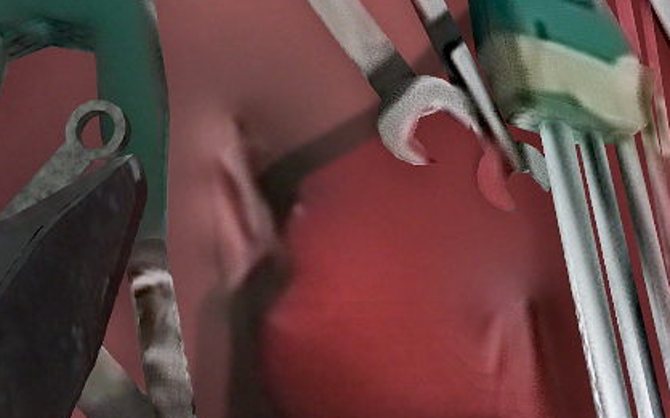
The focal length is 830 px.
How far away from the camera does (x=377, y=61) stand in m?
0.260

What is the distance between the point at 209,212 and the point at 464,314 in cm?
8.1

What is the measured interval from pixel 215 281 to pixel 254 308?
1.4cm

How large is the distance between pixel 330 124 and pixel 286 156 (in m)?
0.018

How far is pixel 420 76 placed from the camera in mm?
258

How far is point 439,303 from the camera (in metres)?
0.245

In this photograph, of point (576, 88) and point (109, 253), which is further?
point (576, 88)

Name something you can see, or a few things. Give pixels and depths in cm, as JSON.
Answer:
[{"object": "open end wrench", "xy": [415, 101], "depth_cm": 25.6}]

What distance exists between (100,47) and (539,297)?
0.147 m

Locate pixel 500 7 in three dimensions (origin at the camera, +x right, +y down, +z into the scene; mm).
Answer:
(51, -62, 252)

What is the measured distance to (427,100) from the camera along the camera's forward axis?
256 mm

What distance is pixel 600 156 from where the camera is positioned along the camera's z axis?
246 millimetres

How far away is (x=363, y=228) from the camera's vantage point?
0.250 meters

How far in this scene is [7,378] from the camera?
0.087 metres

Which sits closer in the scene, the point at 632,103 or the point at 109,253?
the point at 109,253

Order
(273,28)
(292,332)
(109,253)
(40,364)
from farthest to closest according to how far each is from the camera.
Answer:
(273,28) → (292,332) → (109,253) → (40,364)

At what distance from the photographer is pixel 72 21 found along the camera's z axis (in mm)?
240

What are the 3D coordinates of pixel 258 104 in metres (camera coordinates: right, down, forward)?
(-0.024, -0.032, 0.259)
